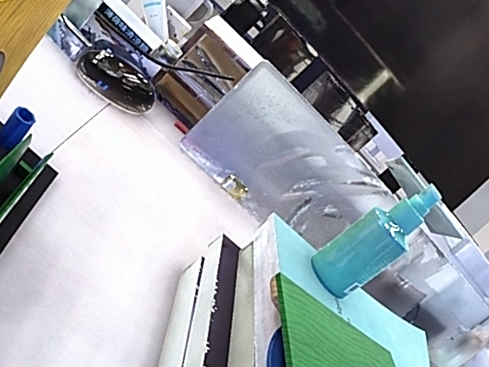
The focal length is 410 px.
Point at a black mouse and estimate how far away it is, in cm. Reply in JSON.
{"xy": [98, 64], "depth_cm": 45.6}
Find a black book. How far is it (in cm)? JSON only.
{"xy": [214, 314], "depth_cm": 25.6}
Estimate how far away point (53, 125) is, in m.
0.359
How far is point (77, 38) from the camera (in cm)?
46.9
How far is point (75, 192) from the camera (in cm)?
31.9
